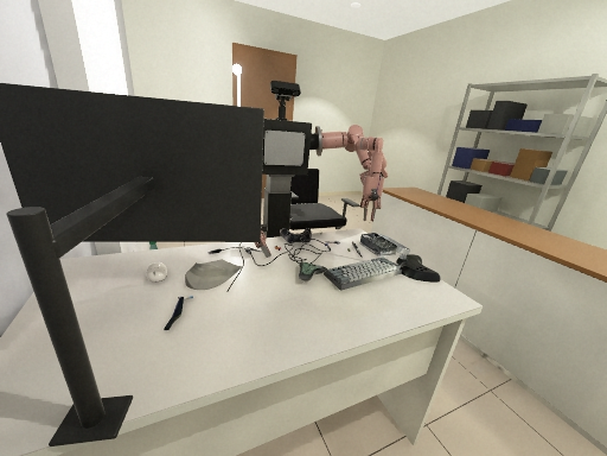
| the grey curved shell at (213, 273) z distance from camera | 0.936 m |
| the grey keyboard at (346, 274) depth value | 0.944 m |
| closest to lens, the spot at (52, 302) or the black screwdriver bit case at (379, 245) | the spot at (52, 302) |
